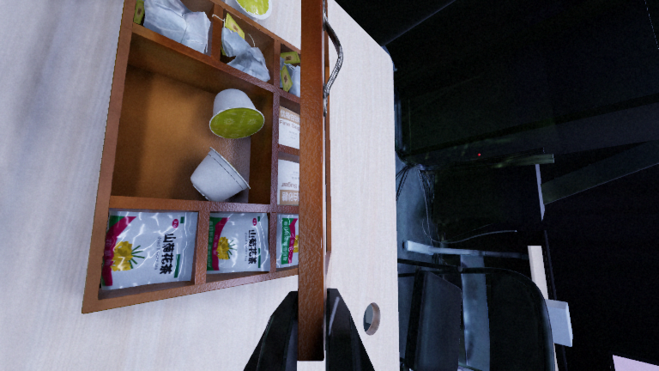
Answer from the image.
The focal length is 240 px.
**Question:** Ranking the white capsule located at 226,124 and the spot at pixel 464,140 by distance from the camera, which comes out farther?
**Answer:** The spot at pixel 464,140

**Question:** What distance is the black chair located at 525,342 from the camera at? Report lengths in inches. Round it.
**Answer:** Approx. 26 in

**Question:** What depth does the camera see the spot at pixel 537,319 at? Report lengths in inches. Round it.
**Answer:** Approx. 26 in

